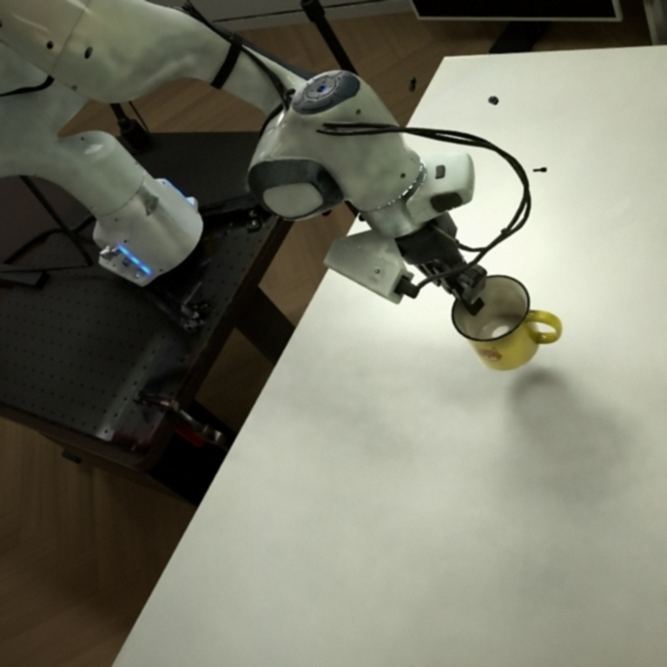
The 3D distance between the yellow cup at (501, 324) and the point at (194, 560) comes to 21.3 inches.
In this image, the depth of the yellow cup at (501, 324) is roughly 40.8 inches.
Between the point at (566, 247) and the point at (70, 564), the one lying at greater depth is the point at (70, 564).
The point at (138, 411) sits 49.8 inches from the camera.
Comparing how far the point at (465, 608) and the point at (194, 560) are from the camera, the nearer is the point at (465, 608).
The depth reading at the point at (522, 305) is 39.4 inches.
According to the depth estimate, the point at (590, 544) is 35.3 inches from the camera.
